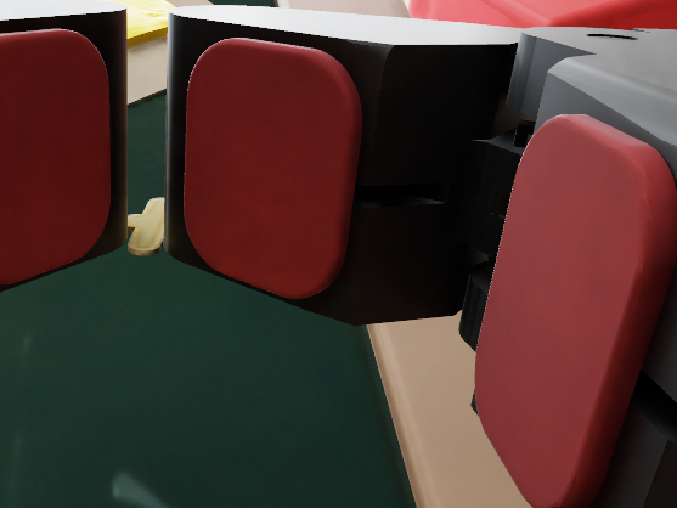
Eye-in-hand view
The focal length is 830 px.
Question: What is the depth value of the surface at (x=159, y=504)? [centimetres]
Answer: 20.7 centimeters

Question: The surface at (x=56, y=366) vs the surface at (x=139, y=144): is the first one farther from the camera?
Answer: no

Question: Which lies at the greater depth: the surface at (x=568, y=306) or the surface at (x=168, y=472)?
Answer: the surface at (x=168, y=472)

